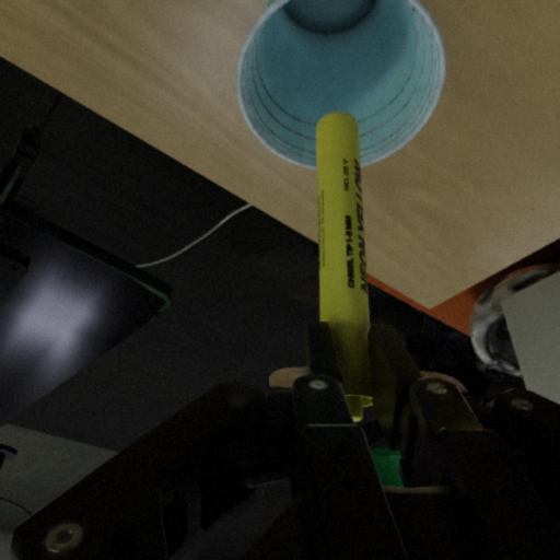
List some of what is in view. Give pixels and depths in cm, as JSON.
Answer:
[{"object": "yellow highlighter", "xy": [338, 226], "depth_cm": 18.5}]

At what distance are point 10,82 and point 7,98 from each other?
0.050 metres

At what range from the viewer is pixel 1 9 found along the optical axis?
32.9cm

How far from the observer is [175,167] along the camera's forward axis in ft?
4.581

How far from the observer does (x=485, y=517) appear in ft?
0.268

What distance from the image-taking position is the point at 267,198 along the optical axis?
1.481 feet

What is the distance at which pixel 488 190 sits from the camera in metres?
0.441

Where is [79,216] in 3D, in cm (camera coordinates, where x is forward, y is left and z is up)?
(154.3, 59.6, 19.0)

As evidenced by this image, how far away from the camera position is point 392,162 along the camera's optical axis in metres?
0.419

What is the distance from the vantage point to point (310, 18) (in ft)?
1.077

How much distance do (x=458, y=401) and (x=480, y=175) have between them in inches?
13.82

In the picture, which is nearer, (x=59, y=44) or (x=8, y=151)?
(x=59, y=44)

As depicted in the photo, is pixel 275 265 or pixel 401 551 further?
pixel 275 265

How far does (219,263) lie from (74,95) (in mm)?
1330

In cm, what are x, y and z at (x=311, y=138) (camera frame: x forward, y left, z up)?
(28.2, -1.7, 7.7)

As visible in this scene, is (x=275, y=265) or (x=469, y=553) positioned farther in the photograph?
(x=275, y=265)

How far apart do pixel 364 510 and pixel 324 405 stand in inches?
1.39

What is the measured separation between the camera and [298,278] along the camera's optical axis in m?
1.759
